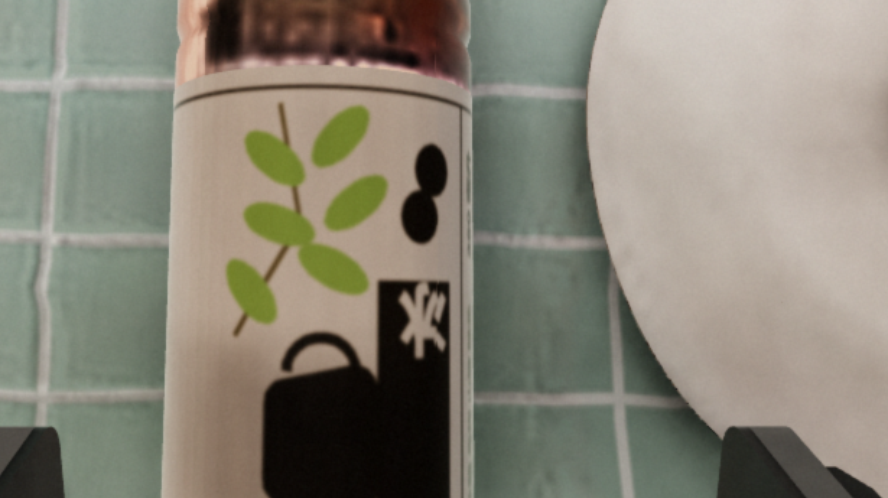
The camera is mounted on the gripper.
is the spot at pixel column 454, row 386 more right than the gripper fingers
yes
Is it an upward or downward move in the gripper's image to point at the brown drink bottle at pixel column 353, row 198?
up
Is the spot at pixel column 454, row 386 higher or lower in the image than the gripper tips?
higher
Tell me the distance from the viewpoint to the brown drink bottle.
0.17 m
